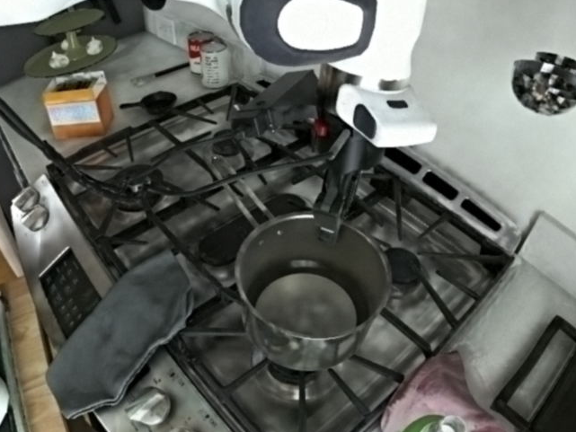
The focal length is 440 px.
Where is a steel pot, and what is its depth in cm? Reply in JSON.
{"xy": [319, 306], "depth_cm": 55.1}
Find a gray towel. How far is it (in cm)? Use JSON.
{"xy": [102, 363], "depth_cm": 57.7}
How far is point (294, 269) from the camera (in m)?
0.588
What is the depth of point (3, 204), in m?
1.494
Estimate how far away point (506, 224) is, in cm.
69.9
